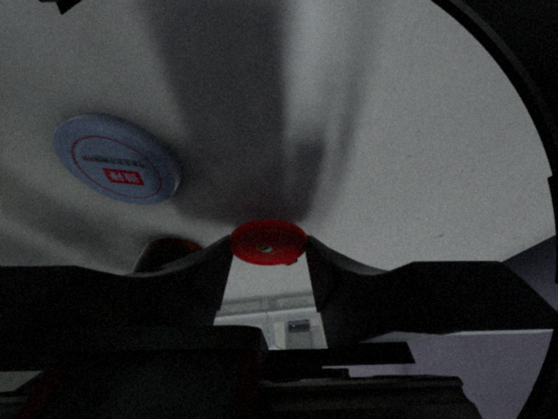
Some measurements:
What distance separates pixel (25, 91) from pixel (132, 128)?
A. 0.09 m
B. 0.05 m
B.

How far does the camera sit from pixel (132, 128)?
A. 0.14 m
B. 0.09 m
B.

Is pixel (318, 54) more than 0.2 m from where the picture was taken?
A. Yes
B. No
B.

Tell me the distance between the camera and pixel (496, 87).
A. 0.02 m
B. 0.09 m
C. 0.04 m
B.

Could you check which is nearer to the camera, pixel (289, 52) or pixel (531, 279)?
A. pixel (289, 52)
B. pixel (531, 279)
A.

